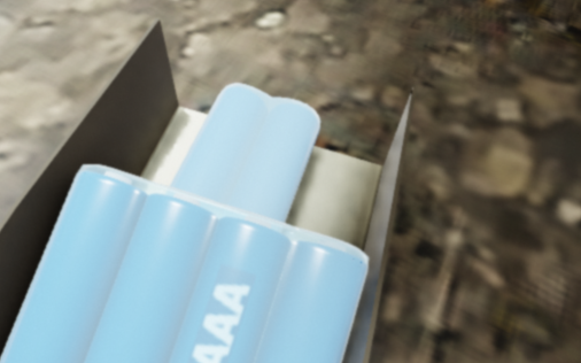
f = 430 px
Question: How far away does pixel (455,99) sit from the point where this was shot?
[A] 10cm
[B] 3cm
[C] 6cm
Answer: [A]

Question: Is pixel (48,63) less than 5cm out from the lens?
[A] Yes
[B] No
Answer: [B]

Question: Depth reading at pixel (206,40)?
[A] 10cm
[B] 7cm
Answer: [A]

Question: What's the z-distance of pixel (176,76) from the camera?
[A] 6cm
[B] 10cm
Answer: [B]

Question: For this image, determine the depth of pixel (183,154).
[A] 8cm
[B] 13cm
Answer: [A]

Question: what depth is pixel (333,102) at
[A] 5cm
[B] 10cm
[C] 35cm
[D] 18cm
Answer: [B]

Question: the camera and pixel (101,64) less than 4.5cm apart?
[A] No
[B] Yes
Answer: [A]

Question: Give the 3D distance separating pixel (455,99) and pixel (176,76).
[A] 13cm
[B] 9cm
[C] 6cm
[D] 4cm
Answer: [C]

